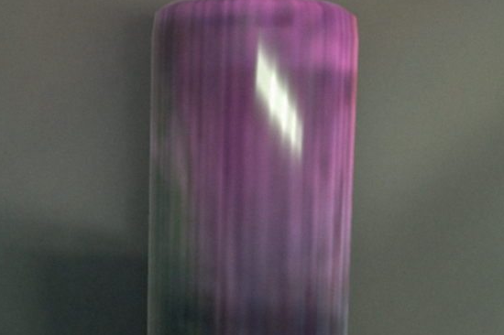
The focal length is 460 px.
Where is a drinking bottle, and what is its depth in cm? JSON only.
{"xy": [226, 91], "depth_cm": 12.9}
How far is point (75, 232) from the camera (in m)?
0.207
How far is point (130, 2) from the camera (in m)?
0.194
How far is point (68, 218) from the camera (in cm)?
20.6
